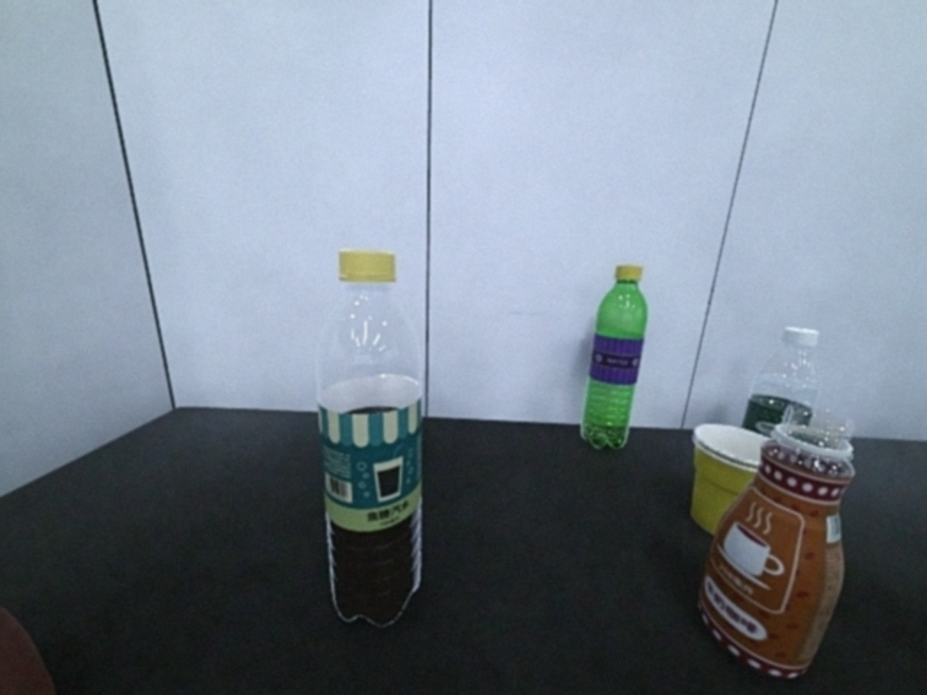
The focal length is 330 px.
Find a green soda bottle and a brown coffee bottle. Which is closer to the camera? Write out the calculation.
Green soda bottle: at (611, 404), depth ≈ 42.5 cm
Brown coffee bottle: at (779, 545), depth ≈ 18.4 cm
Depths: 18.4 < 42.5
Closer: brown coffee bottle
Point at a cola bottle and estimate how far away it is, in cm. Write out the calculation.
Location: (387, 539)
Edge pixels: (321, 453), (421, 453)
Apparent size = 421 - 321 = 100 px
Physical size ≈ 5.8 cm
Depth = focal length * physical size / apparent size = 330 * 5.8 / 100 = 19.1 cm
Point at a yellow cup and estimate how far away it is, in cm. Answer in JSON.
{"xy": [748, 449], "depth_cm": 32.6}
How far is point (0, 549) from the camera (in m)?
0.265
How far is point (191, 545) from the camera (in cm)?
27.6
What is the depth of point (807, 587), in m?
0.178
